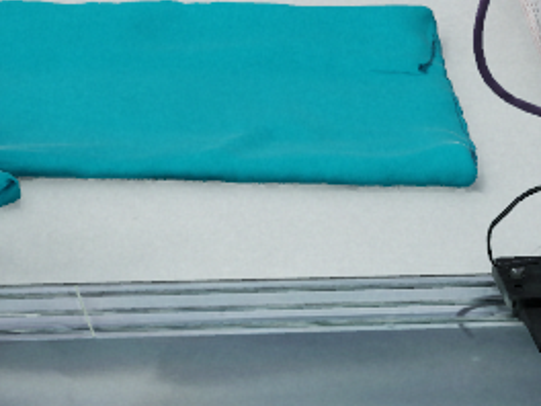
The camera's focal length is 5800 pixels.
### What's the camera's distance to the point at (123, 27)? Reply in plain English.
Looks like 4.62 m.

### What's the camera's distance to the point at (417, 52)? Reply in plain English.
Looks like 4.60 m.

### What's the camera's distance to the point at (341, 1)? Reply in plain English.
Looks like 4.73 m.

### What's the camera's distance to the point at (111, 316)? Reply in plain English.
Looks like 4.16 m.

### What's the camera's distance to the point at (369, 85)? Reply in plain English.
Looks like 4.56 m.

